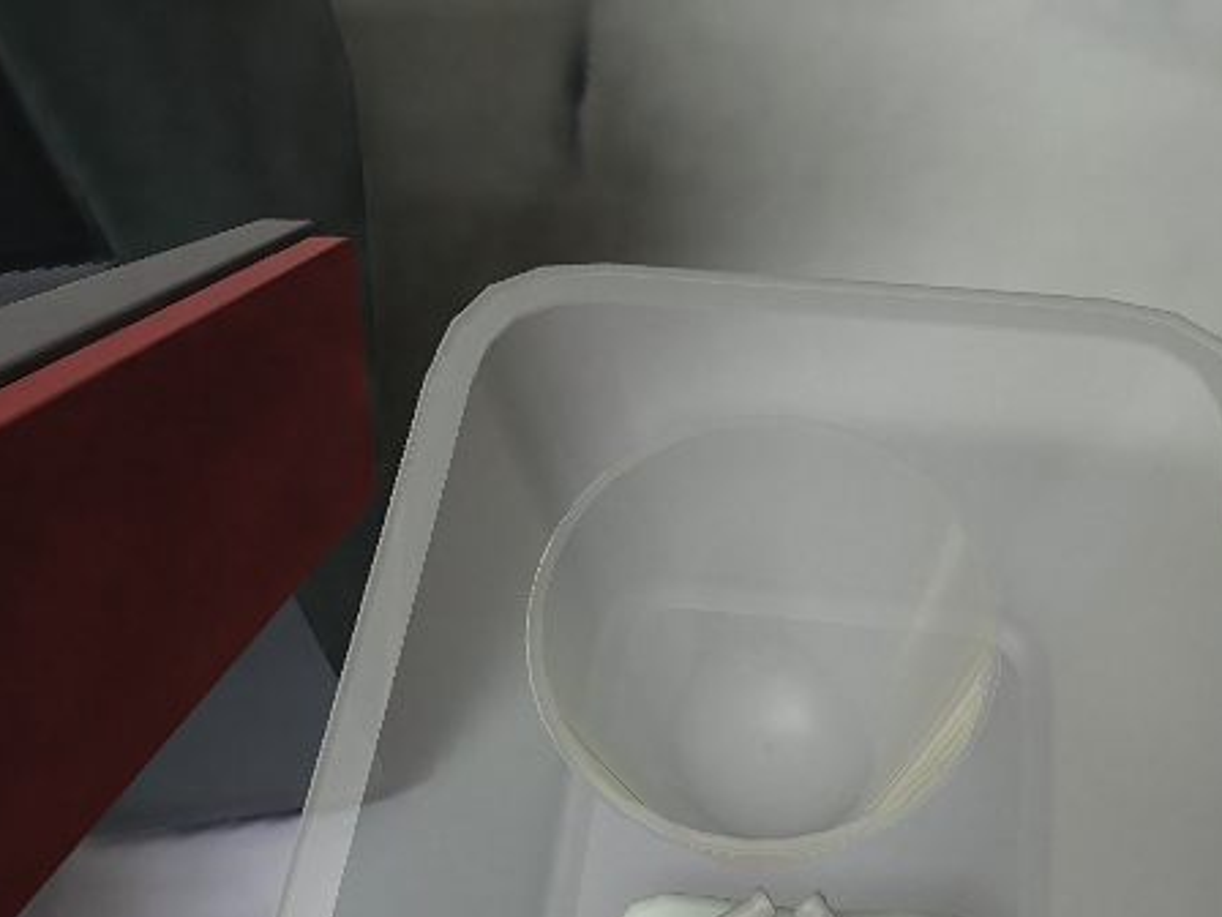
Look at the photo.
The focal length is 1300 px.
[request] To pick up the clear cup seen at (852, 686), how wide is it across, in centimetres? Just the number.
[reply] 6.5
